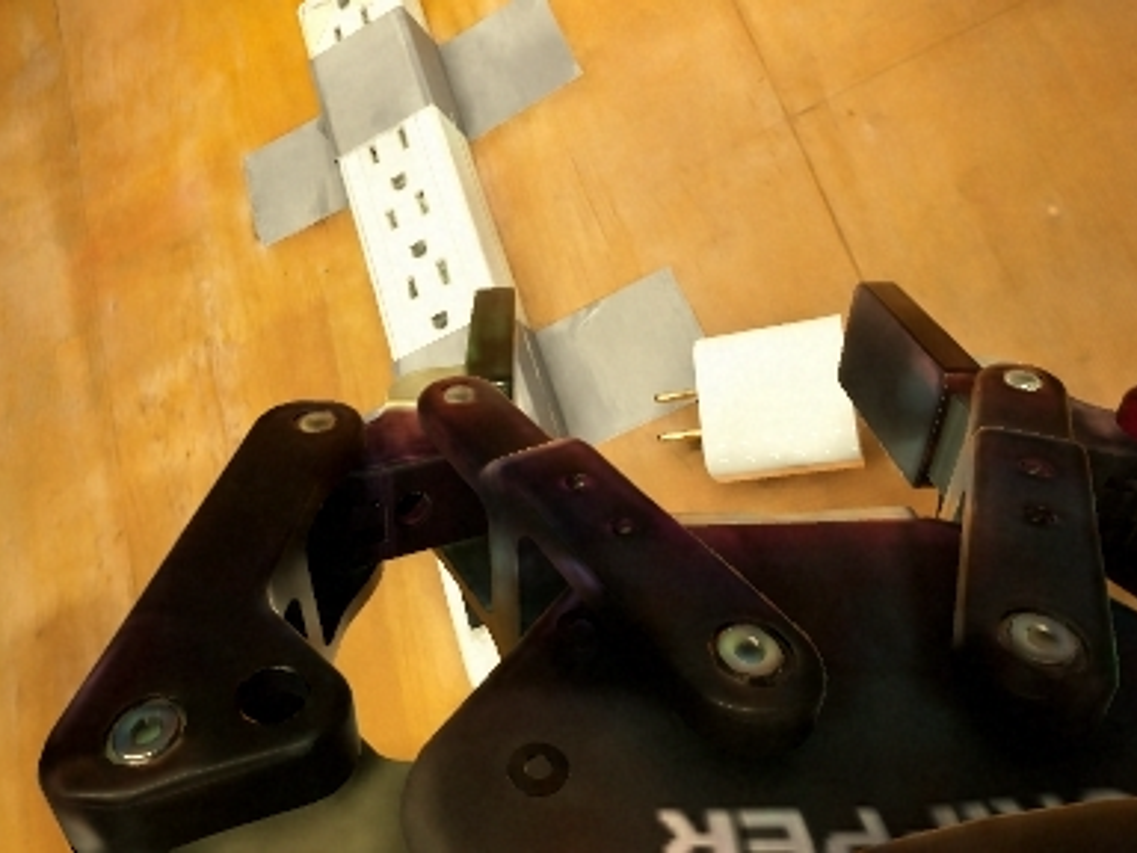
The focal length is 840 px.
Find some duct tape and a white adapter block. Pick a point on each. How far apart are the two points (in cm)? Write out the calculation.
Duct tape: at (410, 75), depth ≈ 30.2 cm
White adapter block: at (744, 392), depth ≈ 23.6 cm
Offset across the image ≈ 15.8 cm
Depth offset = 30.2 − 23.6 = 6.6 cm
Total distance = √(offset across the image² + depth offset²) = √(15.8² + 6.6²) = 17.1 cm
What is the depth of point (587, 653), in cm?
7.9
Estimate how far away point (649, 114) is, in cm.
29.4
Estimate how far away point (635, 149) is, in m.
0.29
